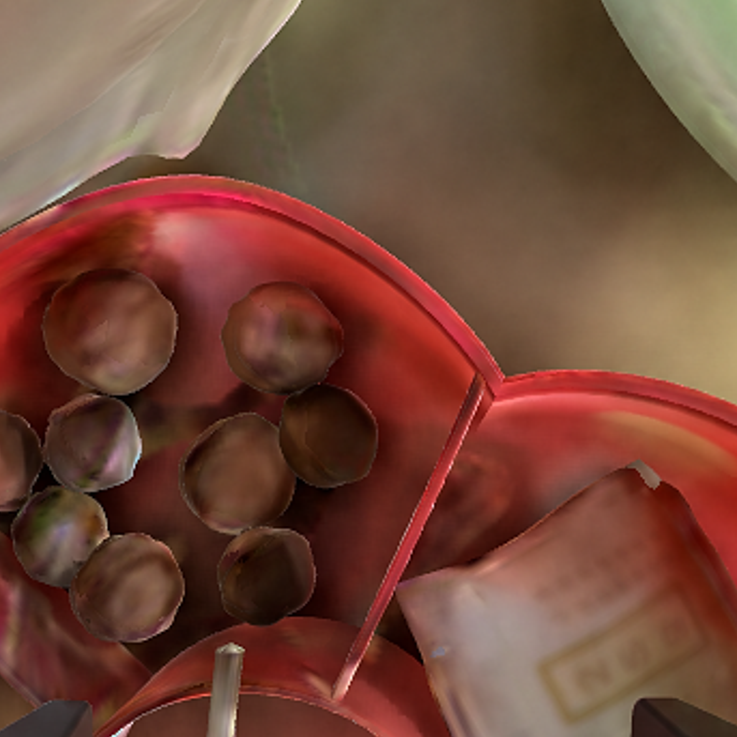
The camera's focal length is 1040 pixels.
Prompt: Estimate the camera's range to the walnut at 78,460. Measure in inches.
Response: 9.1 inches

Prompt: By how much does the camera's distance to the spot at pixel 91,435 exceed its distance to the spot at pixel 675,402? Measure in inches.
Response: 1.5 inches

Prompt: The spot at pixel 119,583 is how far from the camera? Measure in inches.
Response: 9.0 inches

Prompt: Say the depth of the spot at pixel 680,351. Measure in inches.
Response: 9.7 inches

Prompt: Tell me the distance from the viewpoint to the spot at pixel 564,407. Measure in inches.
Response: 8.9 inches

